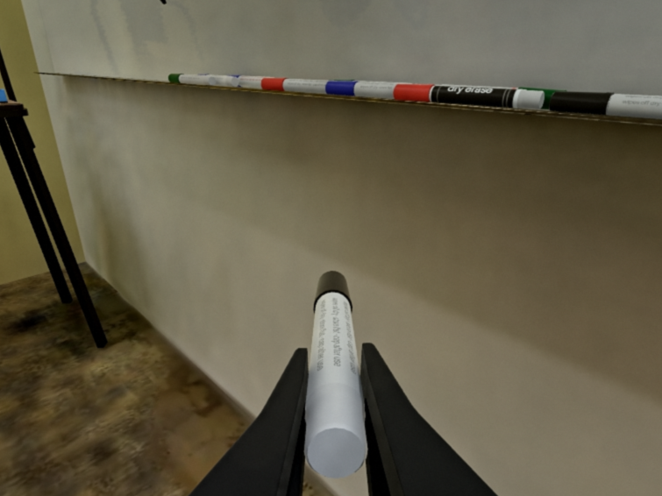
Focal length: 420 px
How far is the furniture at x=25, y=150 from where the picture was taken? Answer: 1094 mm.
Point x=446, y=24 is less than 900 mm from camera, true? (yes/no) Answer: Yes.
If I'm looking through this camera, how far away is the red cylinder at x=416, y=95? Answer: 400 mm.
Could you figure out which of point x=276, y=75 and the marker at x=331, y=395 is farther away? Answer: Point x=276, y=75.
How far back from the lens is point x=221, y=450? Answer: 998 mm.
